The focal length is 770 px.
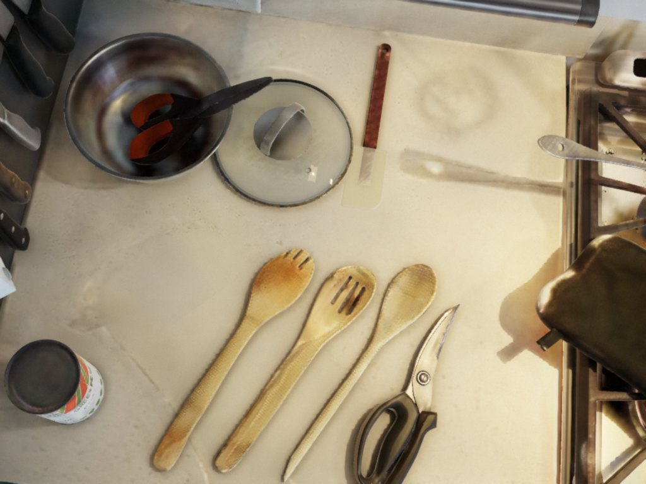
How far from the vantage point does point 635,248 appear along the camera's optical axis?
0.873 metres

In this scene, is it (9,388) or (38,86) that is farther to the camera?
(38,86)

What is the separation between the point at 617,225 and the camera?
0.923 m

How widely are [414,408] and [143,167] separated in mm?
441

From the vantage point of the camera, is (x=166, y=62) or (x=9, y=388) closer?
(x=9, y=388)

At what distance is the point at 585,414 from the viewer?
85.5 cm

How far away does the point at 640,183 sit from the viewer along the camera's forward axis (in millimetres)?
1024

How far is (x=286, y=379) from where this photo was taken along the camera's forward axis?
884 mm

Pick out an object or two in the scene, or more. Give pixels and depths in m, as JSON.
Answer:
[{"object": "scissors", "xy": [417, 390], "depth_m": 0.880}, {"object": "utensil", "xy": [363, 192], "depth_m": 0.964}, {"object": "slotted wooden spoon", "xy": [328, 322], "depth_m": 0.910}, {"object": "wooden spork", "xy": [281, 281], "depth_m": 0.923}]

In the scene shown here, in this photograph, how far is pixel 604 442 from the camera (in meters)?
0.910

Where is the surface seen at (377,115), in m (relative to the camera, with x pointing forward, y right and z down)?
(0.998, 0.071, -0.164)

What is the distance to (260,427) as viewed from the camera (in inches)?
34.05

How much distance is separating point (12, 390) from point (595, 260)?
635 millimetres

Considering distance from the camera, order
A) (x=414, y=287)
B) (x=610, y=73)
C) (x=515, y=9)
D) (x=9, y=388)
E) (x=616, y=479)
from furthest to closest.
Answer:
(x=610, y=73), (x=414, y=287), (x=616, y=479), (x=9, y=388), (x=515, y=9)

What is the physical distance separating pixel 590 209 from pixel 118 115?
0.598 metres

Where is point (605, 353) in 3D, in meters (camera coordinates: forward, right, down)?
(0.836, 0.306, 0.120)

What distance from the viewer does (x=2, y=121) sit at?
0.795 meters

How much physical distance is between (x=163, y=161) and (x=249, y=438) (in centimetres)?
35.8
